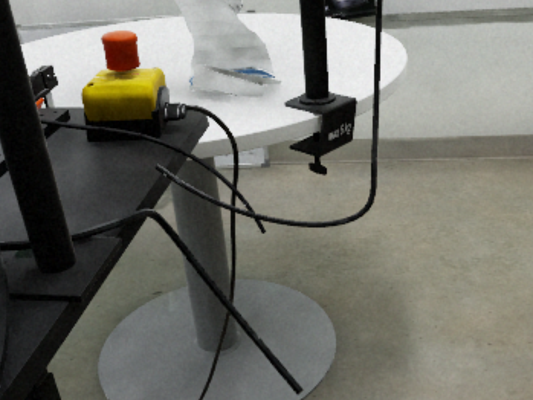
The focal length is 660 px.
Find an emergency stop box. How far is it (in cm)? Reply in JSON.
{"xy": [122, 86], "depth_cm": 68.1}
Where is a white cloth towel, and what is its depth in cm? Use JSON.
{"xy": [232, 54], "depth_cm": 109.6}
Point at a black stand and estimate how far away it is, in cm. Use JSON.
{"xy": [336, 121], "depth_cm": 98.9}
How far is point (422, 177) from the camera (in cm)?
243.6
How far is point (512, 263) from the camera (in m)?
1.896
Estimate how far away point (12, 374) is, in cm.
39.1
